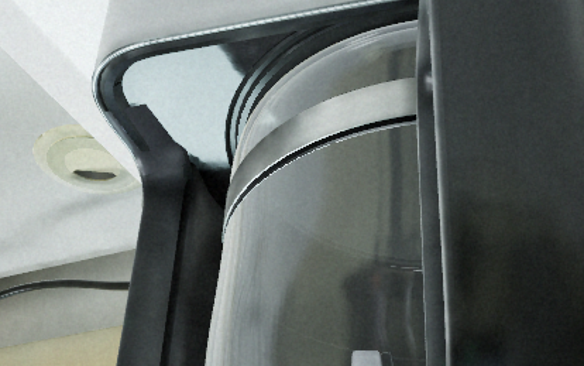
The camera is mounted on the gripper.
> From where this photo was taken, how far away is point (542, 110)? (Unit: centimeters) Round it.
Its depth is about 15 cm.
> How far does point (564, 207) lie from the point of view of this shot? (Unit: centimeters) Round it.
The camera is 14 cm from point (564, 207).
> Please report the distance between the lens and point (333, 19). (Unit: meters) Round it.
I'd say 0.25 m.
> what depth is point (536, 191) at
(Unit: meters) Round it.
The camera is 0.14 m from point (536, 191).
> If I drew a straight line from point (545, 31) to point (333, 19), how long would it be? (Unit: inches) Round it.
~4 in
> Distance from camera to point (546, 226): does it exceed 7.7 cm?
Yes.
